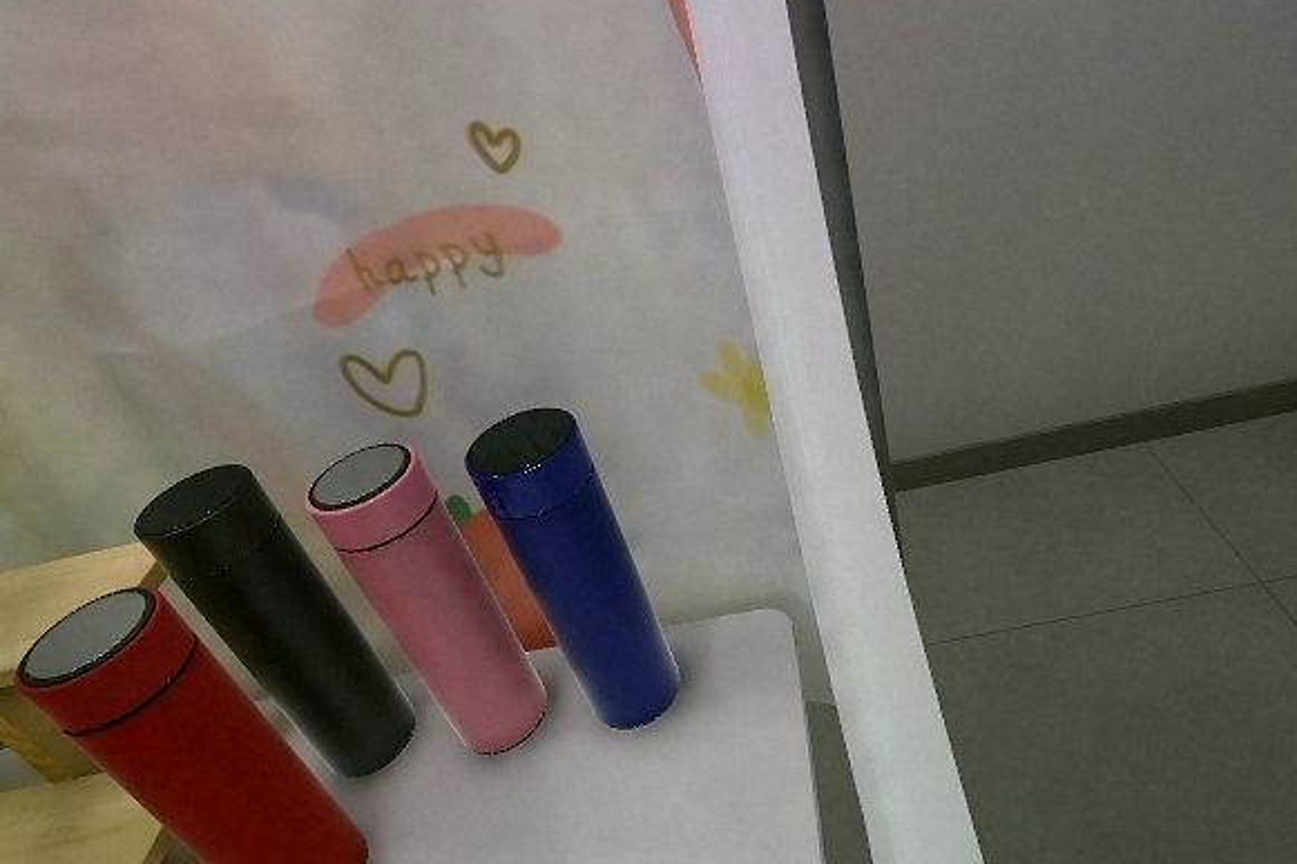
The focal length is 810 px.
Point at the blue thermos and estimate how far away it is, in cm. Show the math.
Position in the image: (583, 548)
Opposite edges: (548, 625), (644, 585)
Size in pixels = sqrt((644 - 548)^2 + (625 - 585)^2) = 104 px
Real size ≈ 6.2 cm
Distance = focal length * real size / size in pixels = 810 * 6.2 / 104 = 48.3 cm
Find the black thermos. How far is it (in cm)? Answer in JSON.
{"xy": [313, 677], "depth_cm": 50.1}
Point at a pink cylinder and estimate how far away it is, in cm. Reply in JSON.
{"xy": [364, 505], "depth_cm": 42.6}
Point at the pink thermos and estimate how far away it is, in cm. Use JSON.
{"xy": [490, 659], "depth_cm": 50.6}
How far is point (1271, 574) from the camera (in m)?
1.384
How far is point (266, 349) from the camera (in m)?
0.507
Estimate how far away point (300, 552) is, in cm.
49.0
